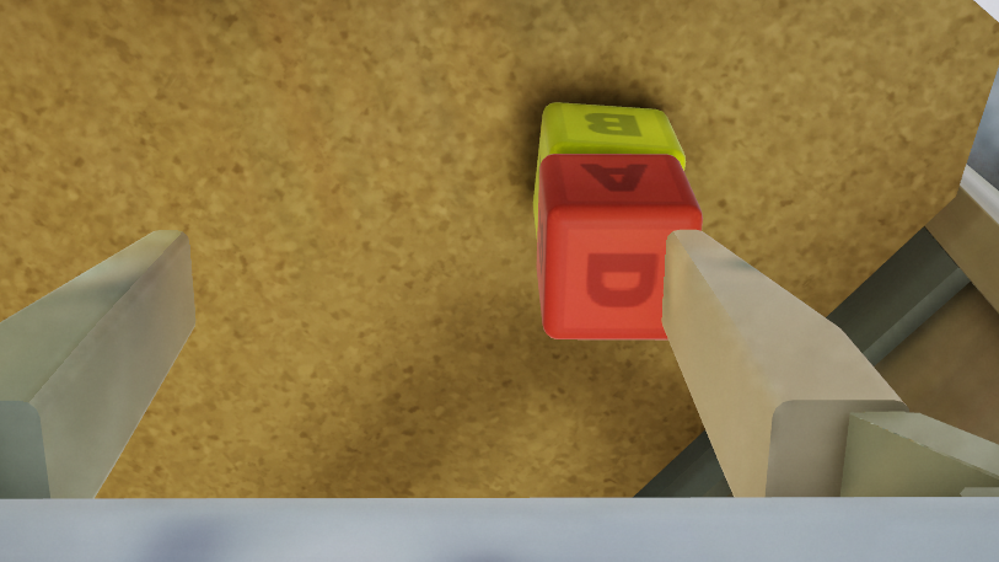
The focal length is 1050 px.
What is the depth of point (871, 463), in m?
0.111
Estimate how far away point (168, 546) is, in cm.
7.4
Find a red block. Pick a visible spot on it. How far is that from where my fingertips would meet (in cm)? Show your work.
Where the fingertips would meet: at (428, 278), depth ~ 17.8 cm
Red block: at (594, 204), depth ~ 22.9 cm
Forward = object depth - fingertip depth = 22.9 - 17.8 = 5.1 cm
Right of the fingertips ~ 3.4 cm
Down from the fingertips ~ -1.3 cm
Total distance = sqrt(forward**2 + right**2 + down**2) = sqrt(5.1**2 + 3.4**2 + (-1.3)**2) = 6.3 cm
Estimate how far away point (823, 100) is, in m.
0.287
